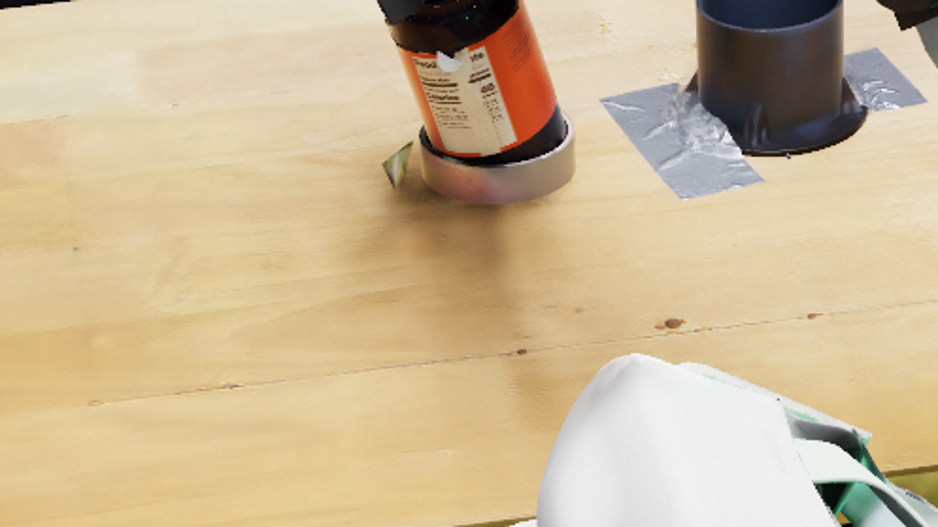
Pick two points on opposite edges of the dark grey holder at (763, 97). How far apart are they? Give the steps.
True size ≈ 8.7 cm
Edge pixels: (691, 80), (846, 80)
Size in the image = 846 - 691 = 155 px
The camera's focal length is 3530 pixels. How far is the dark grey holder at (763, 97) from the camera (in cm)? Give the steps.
Depth = focal length * true size / size in the image = 3530 * 8.7 / 155 = 198.1 cm
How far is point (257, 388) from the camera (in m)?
1.737
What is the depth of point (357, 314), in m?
1.789
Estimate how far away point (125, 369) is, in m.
1.758
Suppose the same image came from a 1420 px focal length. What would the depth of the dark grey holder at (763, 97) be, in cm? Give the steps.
Depth = focal length * true size / size in the image = 1420 * 8.7 / 155 = 79.7 cm
